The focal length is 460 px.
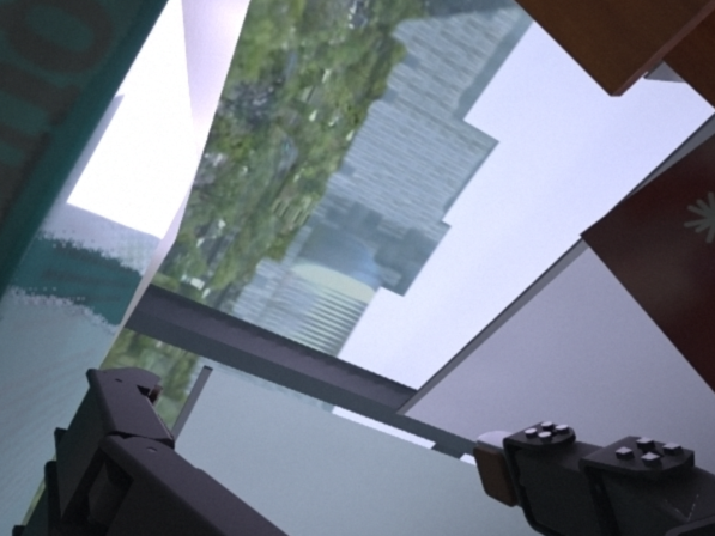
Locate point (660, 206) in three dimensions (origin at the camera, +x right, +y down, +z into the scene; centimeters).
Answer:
(16.8, -3.5, 25.5)

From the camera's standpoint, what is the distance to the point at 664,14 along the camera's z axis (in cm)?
12.6

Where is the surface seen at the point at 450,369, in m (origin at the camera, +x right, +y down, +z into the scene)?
(0.269, 0.291, 1.322)

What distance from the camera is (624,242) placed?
273 millimetres

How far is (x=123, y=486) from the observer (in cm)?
9.3

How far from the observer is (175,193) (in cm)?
23.1

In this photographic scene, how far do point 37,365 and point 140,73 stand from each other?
0.313 feet

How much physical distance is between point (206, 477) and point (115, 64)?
9.2 centimetres

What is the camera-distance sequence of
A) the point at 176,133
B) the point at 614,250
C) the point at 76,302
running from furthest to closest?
the point at 614,250, the point at 176,133, the point at 76,302

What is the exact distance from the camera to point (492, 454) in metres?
0.165

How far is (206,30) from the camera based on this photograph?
0.390 meters

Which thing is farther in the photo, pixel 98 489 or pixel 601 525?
pixel 601 525

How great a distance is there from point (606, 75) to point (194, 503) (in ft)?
0.517

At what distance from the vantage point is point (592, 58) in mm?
141

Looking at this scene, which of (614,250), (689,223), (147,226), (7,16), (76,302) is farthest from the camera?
(614,250)

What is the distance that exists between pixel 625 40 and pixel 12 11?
15.7cm

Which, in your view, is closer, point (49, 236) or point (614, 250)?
point (49, 236)

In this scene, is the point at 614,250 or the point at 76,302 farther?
the point at 614,250

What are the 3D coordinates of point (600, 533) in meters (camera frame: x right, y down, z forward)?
(0.066, 0.072, 0.126)

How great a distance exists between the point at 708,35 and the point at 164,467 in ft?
0.925

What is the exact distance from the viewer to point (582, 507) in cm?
13.0

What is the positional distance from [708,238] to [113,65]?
0.281 meters

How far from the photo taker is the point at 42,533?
106 millimetres
